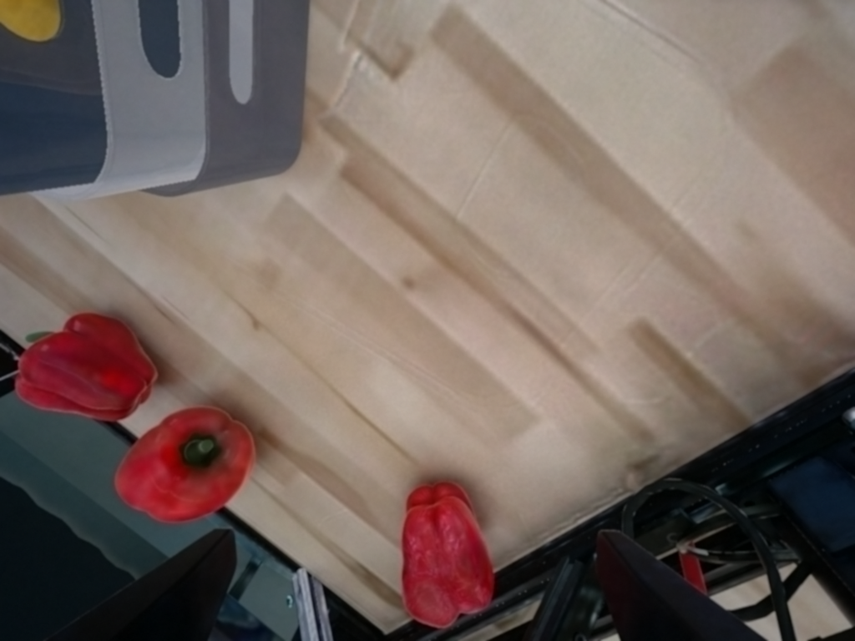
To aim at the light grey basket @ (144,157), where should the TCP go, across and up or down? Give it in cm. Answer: 8.8 cm left, 9.7 cm up.
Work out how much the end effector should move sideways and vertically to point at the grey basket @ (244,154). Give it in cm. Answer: 7.8 cm left, 10.9 cm up.
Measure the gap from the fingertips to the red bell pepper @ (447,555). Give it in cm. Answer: Approx. 17.5 cm.
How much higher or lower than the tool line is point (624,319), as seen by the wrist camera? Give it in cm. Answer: 3.0 cm up.
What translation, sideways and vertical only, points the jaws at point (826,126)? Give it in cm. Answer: 17.9 cm right, 12.2 cm up.
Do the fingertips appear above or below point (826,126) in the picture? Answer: Below.
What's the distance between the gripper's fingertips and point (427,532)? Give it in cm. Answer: Approx. 17.3 cm.
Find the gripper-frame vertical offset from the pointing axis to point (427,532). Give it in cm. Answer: 10.9 cm down.
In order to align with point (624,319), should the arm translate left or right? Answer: Right.
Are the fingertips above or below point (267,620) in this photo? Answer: Above.
